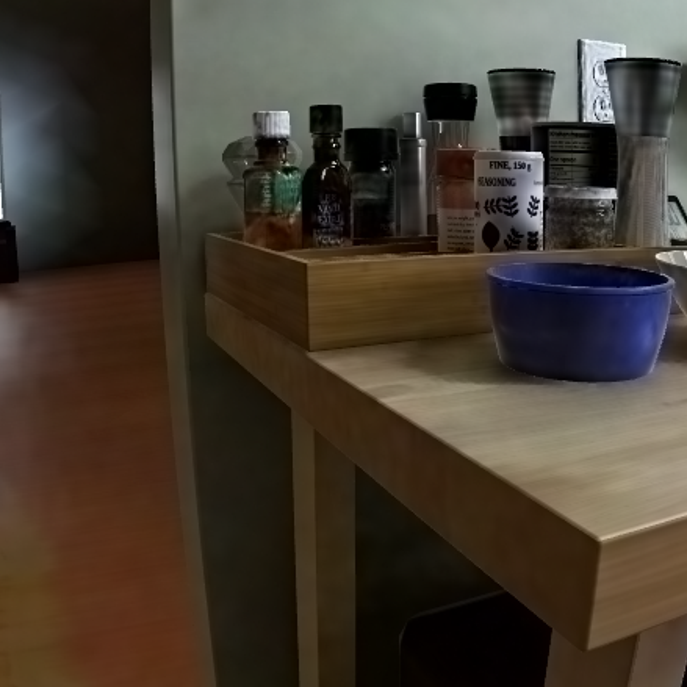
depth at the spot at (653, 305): 15.6 inches.
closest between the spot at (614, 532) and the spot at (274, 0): The spot at (614, 532).
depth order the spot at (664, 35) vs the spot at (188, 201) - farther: The spot at (664, 35).
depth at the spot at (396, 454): 14.4 inches.
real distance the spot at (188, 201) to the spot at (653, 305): 17.3 inches.
